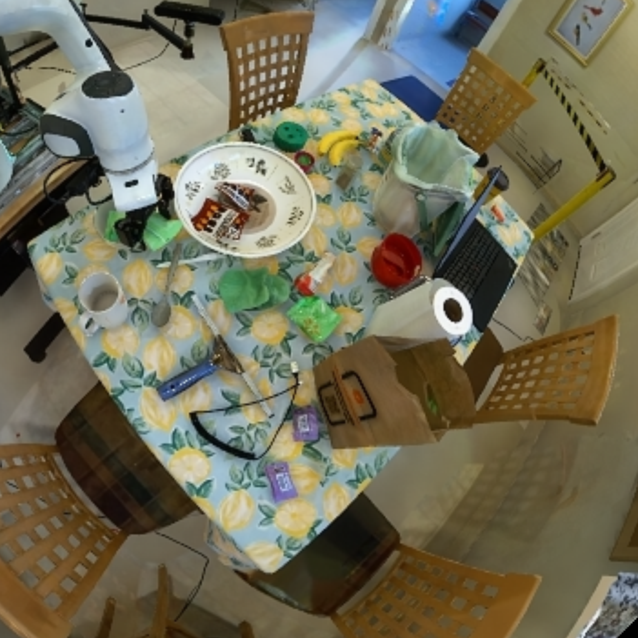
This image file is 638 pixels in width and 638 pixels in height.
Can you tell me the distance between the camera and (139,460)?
814mm

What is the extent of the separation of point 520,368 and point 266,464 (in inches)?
39.17

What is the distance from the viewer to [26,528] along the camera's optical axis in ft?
1.44

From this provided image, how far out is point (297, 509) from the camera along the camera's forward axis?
64.0 cm

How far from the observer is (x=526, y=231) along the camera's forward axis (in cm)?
115.6

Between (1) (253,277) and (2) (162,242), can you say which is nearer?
(2) (162,242)

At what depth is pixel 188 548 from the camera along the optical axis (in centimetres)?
112.8

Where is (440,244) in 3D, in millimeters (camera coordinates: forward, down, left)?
(834, -176, -307)

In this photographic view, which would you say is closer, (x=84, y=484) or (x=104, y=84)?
(x=104, y=84)

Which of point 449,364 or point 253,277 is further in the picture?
point 253,277

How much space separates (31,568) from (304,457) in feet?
1.92

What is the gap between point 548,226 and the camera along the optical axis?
165.1 cm

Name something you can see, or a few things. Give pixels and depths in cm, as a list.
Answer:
- green packet [168,228]: 61.4 cm
- bin [424,164]: 90.3 cm
- chair [319,573]: 85.3 cm
- brown paper bag [420,382]: 60.9 cm
- open laptop [473,248]: 100.0 cm

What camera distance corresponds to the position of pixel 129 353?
24.64 inches

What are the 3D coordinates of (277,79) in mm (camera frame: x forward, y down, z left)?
(1088, -884, 128)

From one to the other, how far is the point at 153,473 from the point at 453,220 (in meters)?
0.99

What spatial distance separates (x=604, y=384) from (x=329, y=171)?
103.0 cm

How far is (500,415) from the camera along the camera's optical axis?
1.04m
